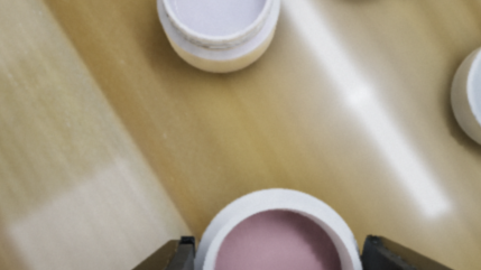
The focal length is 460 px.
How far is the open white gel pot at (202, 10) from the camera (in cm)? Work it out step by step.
Actual size: about 3.4 cm
Edges: (157, 1), (280, 1)
Apparent size = 280 - 157 = 123 px
Depth = focal length * actual size / apparent size = 460 * 3.4 / 123 = 12.7 cm
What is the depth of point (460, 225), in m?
0.138
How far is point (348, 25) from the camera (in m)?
0.141
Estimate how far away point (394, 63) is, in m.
0.140
